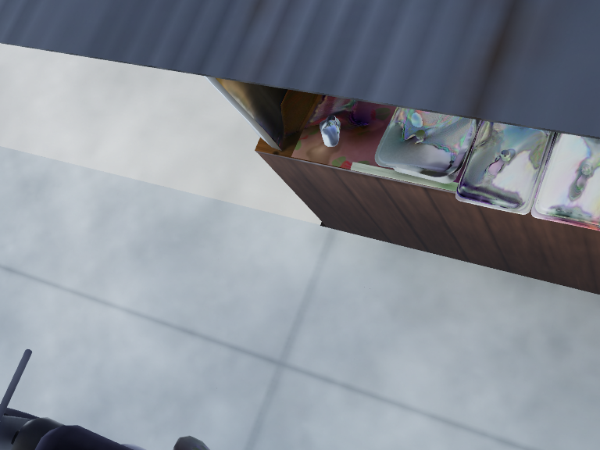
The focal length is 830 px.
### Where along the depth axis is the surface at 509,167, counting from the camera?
282 cm

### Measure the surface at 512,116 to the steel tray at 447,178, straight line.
146 cm

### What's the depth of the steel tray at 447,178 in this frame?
291 cm

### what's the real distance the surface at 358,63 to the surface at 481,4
26 cm

